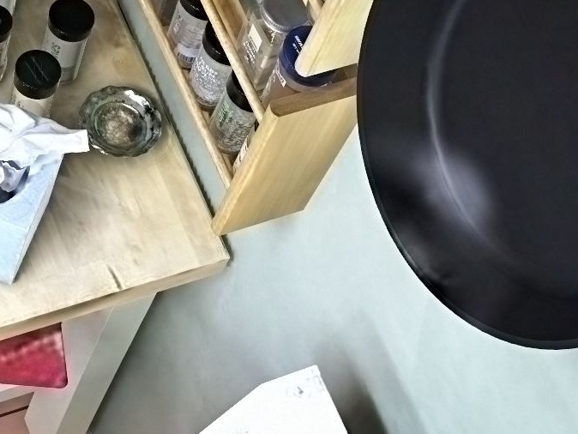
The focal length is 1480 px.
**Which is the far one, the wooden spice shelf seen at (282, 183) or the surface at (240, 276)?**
The surface at (240, 276)

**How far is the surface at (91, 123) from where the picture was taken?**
Approx. 1.65 m

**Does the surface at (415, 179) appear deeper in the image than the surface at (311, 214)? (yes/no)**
No

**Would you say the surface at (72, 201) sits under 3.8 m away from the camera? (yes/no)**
Yes

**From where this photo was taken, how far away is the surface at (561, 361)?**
Approx. 1.13 m

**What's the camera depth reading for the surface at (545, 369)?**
Approx. 1.15 m

